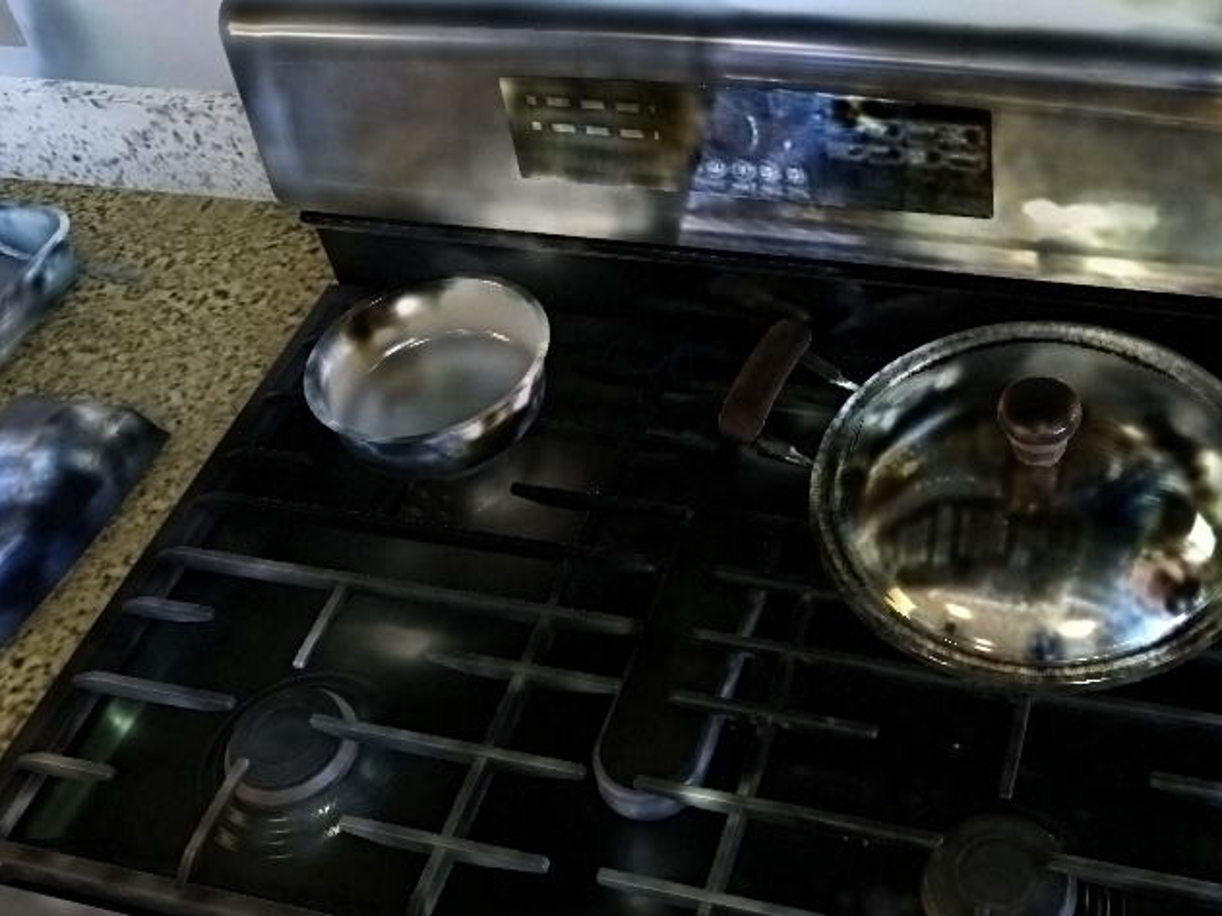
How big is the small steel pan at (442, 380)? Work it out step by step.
Actual size ≈ 16.5 cm
Edge pixels: (304, 376), (543, 376)
Size in the image = 543 − 304 = 239 px
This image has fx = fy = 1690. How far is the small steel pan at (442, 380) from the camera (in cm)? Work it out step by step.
Depth = focal length × actual size ÷ size in the image = 1690 × 16.5 ÷ 239 = 116.7 cm
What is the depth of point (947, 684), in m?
0.97
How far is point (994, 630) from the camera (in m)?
0.90
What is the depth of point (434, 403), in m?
1.19
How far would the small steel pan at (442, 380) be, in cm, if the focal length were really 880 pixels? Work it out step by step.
Depth = focal length × actual size ÷ size in the image = 880 × 16.5 ÷ 239 = 60.8 cm
